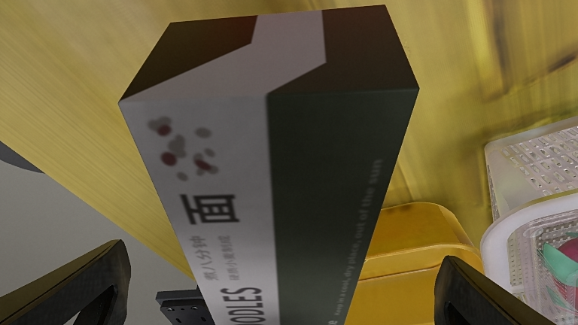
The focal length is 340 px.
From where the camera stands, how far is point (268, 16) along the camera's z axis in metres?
0.09

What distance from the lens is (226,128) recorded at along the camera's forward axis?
74 mm

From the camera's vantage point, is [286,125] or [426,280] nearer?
[286,125]

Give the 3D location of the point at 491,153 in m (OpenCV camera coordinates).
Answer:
(0.170, -0.008, 0.285)

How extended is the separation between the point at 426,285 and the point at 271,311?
334 millimetres

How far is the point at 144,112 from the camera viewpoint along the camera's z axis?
0.07 m

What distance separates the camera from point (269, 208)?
0.09 meters

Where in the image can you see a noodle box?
(281, 117)

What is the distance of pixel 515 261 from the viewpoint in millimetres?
396

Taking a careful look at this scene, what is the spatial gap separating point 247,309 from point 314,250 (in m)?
0.06

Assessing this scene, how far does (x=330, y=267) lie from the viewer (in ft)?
0.39

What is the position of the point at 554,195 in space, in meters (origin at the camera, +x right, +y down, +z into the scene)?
(0.155, 0.019, 0.199)

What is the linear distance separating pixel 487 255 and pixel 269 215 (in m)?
0.20

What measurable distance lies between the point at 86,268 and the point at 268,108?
5.7cm

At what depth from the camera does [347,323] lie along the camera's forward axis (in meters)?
0.42

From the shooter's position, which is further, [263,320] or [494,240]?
[494,240]

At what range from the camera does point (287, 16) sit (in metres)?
0.09
